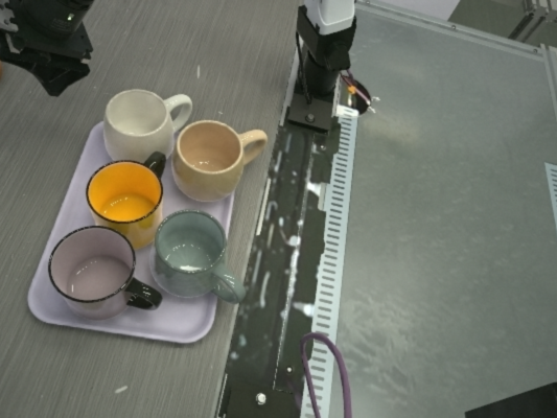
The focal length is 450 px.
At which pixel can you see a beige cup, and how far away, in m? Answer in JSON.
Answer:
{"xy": [222, 156], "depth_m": 0.653}

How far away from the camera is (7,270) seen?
0.53 m

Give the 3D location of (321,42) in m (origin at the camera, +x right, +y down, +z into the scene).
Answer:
(0.061, -0.240, 0.651)

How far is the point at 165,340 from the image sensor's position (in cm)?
52.1

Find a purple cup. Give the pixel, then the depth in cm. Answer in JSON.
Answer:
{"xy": [102, 271], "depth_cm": 54.7}

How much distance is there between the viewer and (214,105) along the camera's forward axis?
726 millimetres

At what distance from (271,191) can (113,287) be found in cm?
25.9

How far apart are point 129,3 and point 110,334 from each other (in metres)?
0.59

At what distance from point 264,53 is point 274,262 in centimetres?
40.2

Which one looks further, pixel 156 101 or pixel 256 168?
pixel 256 168

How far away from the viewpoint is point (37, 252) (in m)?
0.55

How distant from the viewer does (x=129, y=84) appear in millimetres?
710

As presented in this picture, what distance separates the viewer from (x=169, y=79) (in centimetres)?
73.2

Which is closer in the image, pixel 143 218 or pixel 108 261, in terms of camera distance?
pixel 143 218

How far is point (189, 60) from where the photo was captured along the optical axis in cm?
76.3

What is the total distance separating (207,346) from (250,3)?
0.65 meters

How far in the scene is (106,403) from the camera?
1.598 ft

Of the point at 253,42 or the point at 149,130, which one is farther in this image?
the point at 253,42

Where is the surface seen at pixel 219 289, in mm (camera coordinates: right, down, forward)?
(-72, 99, 550)

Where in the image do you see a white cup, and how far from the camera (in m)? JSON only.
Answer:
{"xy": [130, 119], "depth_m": 0.645}

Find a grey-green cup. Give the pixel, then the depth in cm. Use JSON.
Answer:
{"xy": [178, 250], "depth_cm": 58.2}
